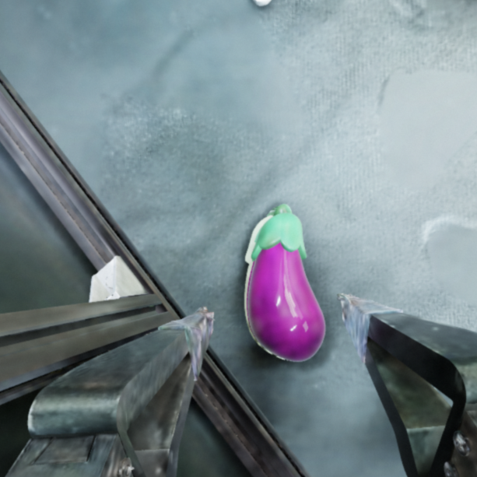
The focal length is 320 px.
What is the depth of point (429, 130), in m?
0.18
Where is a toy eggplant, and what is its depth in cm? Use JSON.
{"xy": [296, 317], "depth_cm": 15.4}
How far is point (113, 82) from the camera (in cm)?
20.1
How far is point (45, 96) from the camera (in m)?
0.21
